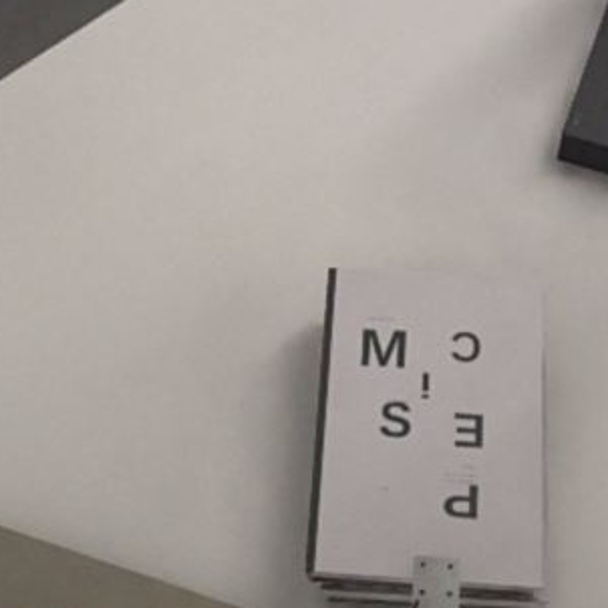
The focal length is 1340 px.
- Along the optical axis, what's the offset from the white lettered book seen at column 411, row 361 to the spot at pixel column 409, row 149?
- 155 mm
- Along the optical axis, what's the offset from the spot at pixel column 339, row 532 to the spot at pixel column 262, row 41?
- 248 mm
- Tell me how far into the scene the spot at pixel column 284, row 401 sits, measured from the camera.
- 1018 mm
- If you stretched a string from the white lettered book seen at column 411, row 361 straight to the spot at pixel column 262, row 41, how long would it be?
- 354 mm
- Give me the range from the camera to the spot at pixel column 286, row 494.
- 991 mm
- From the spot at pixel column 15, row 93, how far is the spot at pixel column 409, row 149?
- 344 mm
